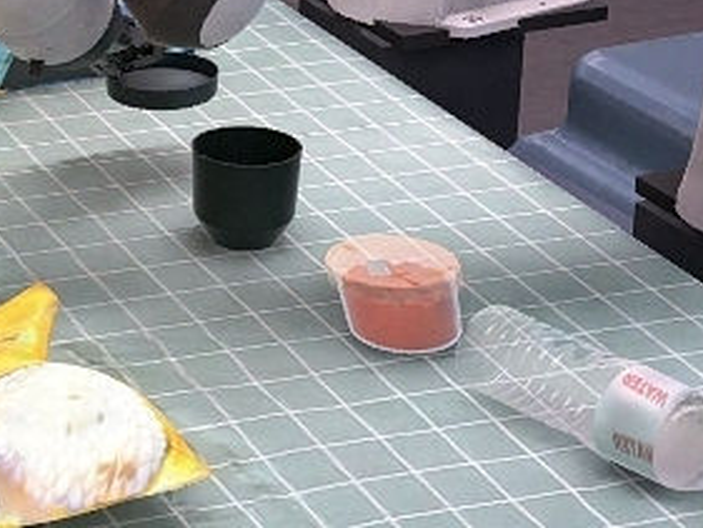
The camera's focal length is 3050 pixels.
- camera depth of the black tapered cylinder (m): 2.1
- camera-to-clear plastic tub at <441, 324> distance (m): 2.0
